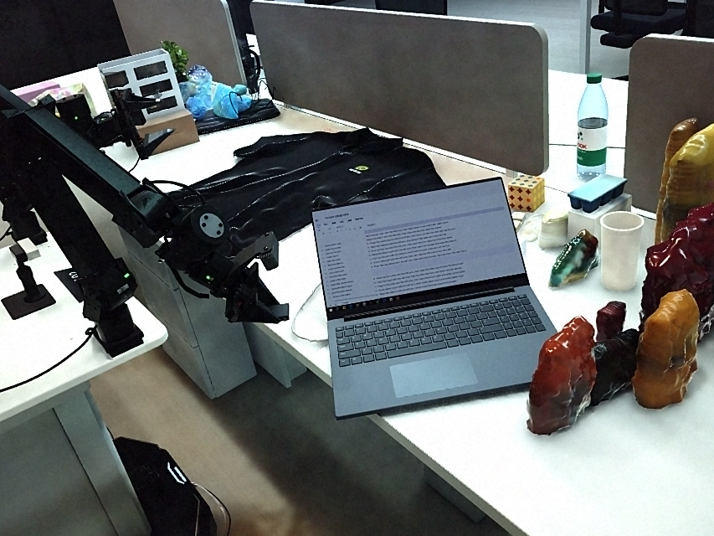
(1) At what distance from the camera does the spot at (x=69, y=203) appear (metres)?
Solution: The camera is 1.067 m from the spot at (x=69, y=203).
(2) How big is the depth gap between the wooden puzzle cube located at (x=533, y=197) and the laptop located at (x=395, y=332) (metres)?
Solution: by 0.287 m
(3) does the blue tray located at (x=605, y=191) exceed 0.7 m in distance from the camera
Answer yes or no.
Solution: Yes.
(4) Which is at less depth: the orange snack bag located at (x=668, y=335) or the spot at (x=485, y=127)?
Solution: That would be the orange snack bag located at (x=668, y=335).
(5) I need to know which is nearer the camera, the spot at (x=391, y=427) or the spot at (x=560, y=200).
Solution: The spot at (x=391, y=427) is the nearer one.
(6) Identify whichever of the spot at (x=699, y=195) and the spot at (x=226, y=413) lies farther from the camera.
Solution: It would be the spot at (x=226, y=413).
(7) Based on this photo, what's the distance between the laptop located at (x=395, y=332) and the wooden puzzle cube located at (x=533, y=197) (metres)?
Solution: Close to 0.483 m.
